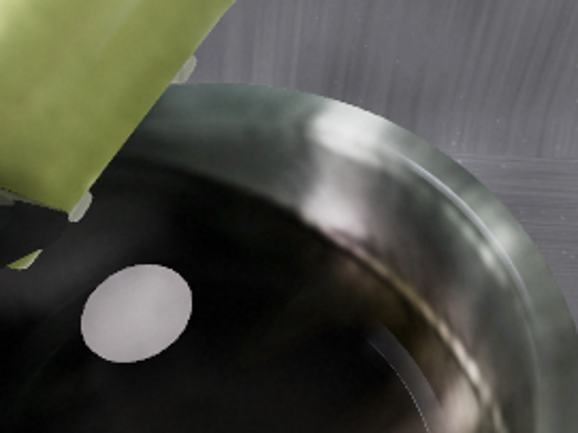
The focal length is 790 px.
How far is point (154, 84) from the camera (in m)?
0.188
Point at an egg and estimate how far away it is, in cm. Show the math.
Pixel: (161, 308)
Opposite edges: (88, 345), (184, 281)
Apparent size = √((184 − 88)² + (345 − 281)²) = 115 px
Actual size ≈ 5.1 cm
Depth = focal length × actual size ÷ apparent size = 790 × 5.1 ÷ 115 = 35.0 cm
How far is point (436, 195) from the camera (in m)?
0.308
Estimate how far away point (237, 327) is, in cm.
39.1
